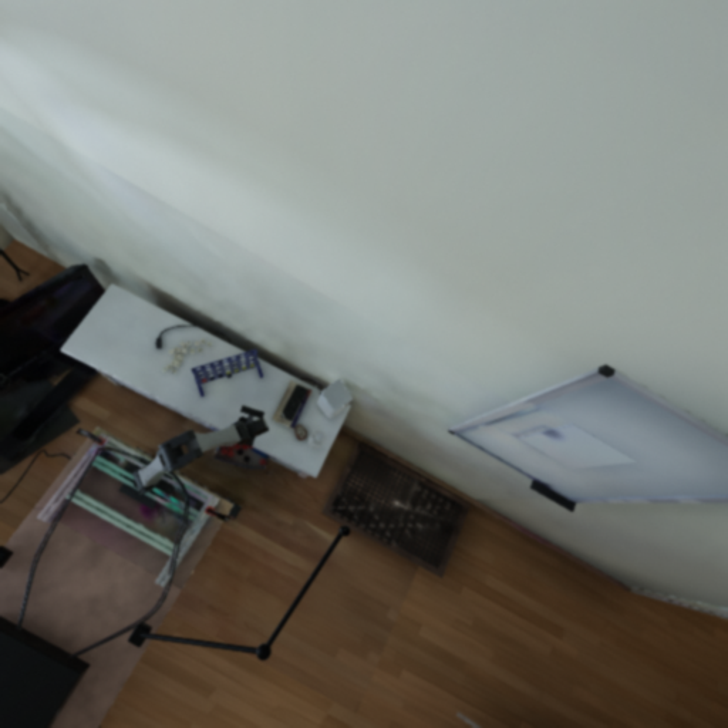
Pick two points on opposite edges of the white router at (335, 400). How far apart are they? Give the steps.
Actual size ~ 11.3 cm
Edge pixels: (326, 388), (342, 409)
Size in the image = sqrt((342 - 326)**2 + (409 - 388)**2) = 26 px
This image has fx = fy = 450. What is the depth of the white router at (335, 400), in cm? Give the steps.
Distance = focal length * actual size / size in the image = 450 * 11.3 / 26 = 195.6 cm
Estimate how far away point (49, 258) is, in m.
2.60
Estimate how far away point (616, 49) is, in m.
0.50
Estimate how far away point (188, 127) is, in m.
0.97
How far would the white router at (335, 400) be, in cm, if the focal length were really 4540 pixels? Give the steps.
Distance = focal length * actual size / size in the image = 4540 * 11.3 / 26 = 1973.2 cm
